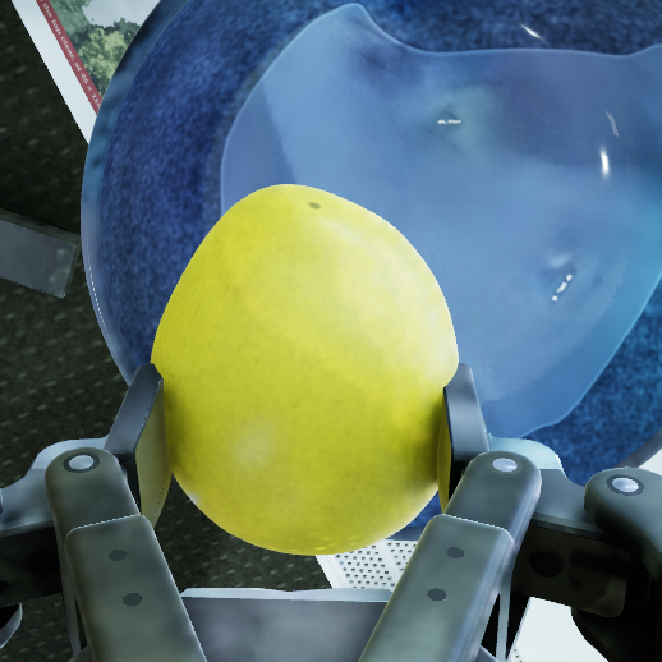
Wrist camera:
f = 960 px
Operator: depth of the yellow lemon seen at [293, 281]
Reply in plain English.
Robot: The yellow lemon seen at [293, 281] sits about 7.0 in away.
Operator: depth of the point at [450, 508]
Reply in plain English.
Robot: The point at [450, 508] sits about 5.7 in away.
Operator: depth of the point at [22, 123]
Reply in plain English.
Robot: The point at [22, 123] sits about 41.8 in away.
Operator: depth of the point at [258, 497]
Reply in plain English.
Robot: The point at [258, 497] sits about 7.2 in away.
Operator: depth of the point at [557, 430]
Reply in plain English.
Robot: The point at [557, 430] sits about 11.9 in away.
